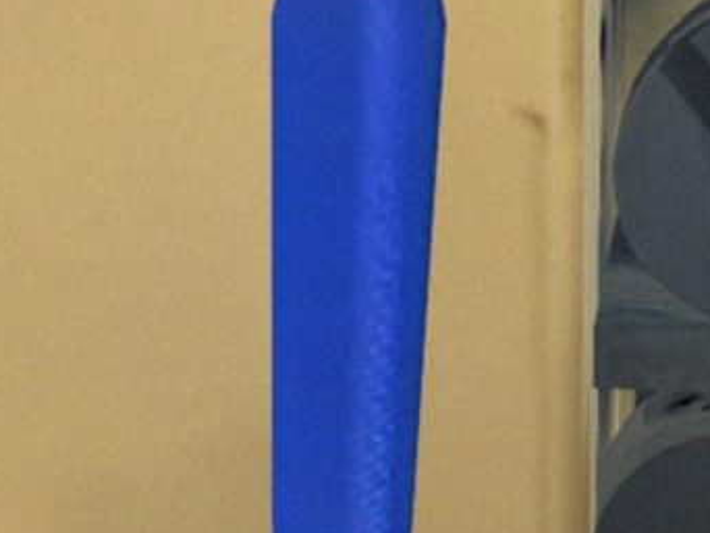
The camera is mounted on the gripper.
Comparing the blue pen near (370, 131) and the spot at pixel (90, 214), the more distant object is the spot at pixel (90, 214).
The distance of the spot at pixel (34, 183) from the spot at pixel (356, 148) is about 10.0 cm.
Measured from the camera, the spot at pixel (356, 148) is 6.8 cm away.
